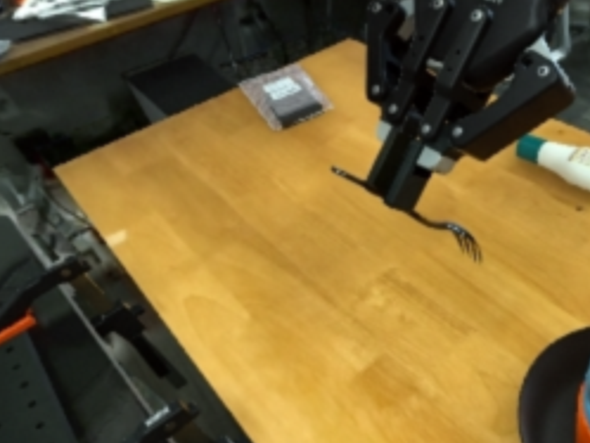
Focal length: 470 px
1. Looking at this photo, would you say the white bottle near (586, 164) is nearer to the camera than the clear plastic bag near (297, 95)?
yes
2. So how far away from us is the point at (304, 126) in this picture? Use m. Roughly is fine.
0.82
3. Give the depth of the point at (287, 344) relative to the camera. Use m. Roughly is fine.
0.50
